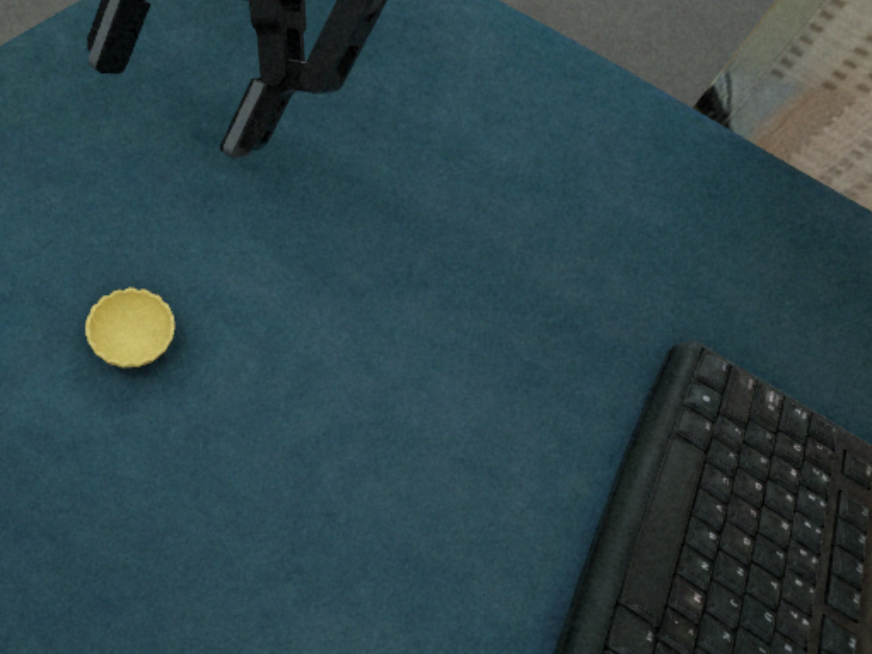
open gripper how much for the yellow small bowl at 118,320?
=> 4.8 centimetres
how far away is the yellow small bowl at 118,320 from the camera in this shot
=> 41.5 centimetres
